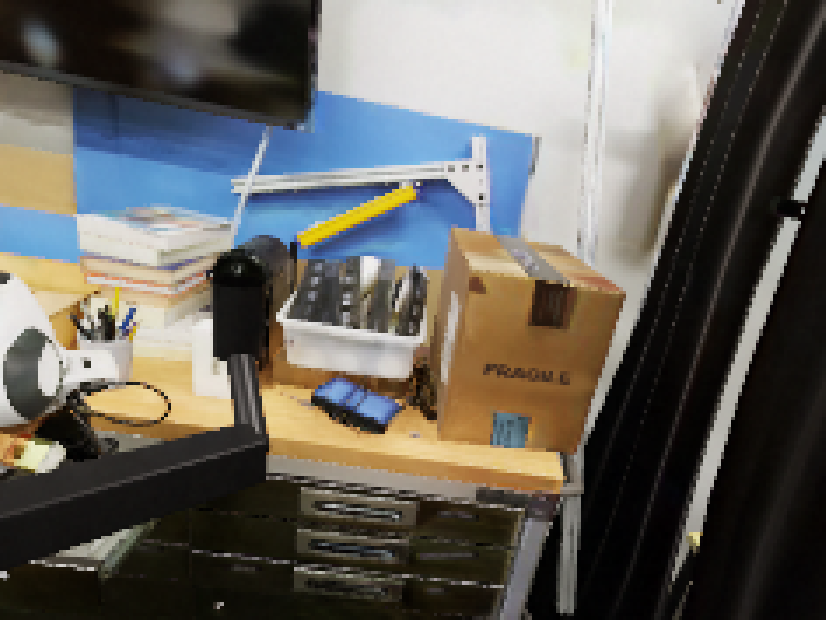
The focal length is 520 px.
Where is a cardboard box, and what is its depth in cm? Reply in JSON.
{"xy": [526, 394], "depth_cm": 89.7}
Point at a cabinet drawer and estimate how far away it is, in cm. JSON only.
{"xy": [439, 555], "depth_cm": 94.8}
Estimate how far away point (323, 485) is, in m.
0.880
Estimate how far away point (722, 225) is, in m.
1.045
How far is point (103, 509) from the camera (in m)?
0.220
